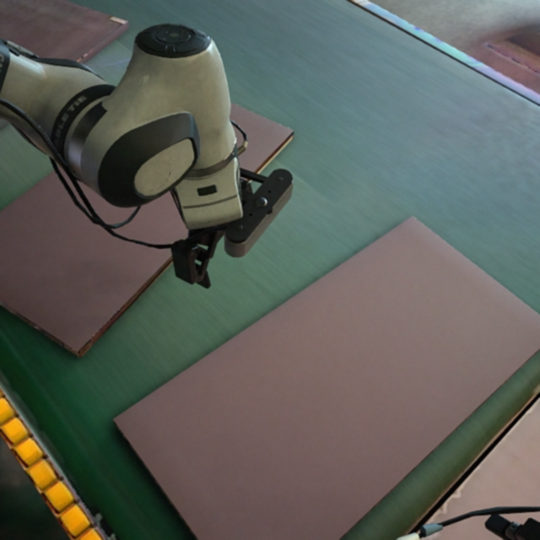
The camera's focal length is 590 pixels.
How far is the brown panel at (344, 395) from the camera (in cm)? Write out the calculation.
Actual size ≈ 30.7 cm
Endpoints: (282, 304), (402, 480)
Apparent size = sqrt((402 - 282)^2 + (480 - 304)^2) = 213 px
Distance from the camera = focal length * actual size / apparent size = 590 * 30.7 / 213 = 85.0 cm
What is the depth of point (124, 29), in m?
1.39
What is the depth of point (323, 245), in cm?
102.0
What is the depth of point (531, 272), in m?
1.00
